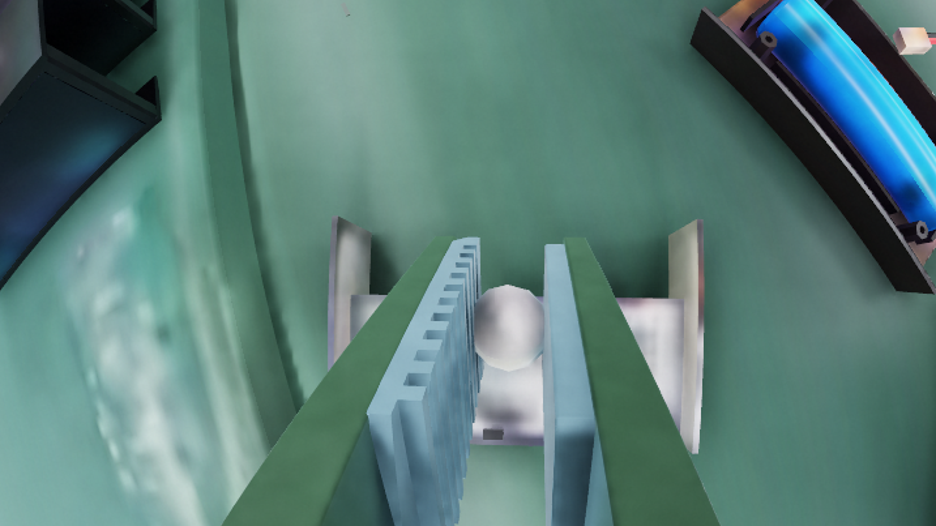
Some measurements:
To face the black battery case located at (863,166) head-on, the hand should translate 8.4 centimeters to the right and 2.4 centimeters up.
Looking down the gripper's axis, the fingertips are behind the black battery case located at (863,166) by 2.9 centimeters.
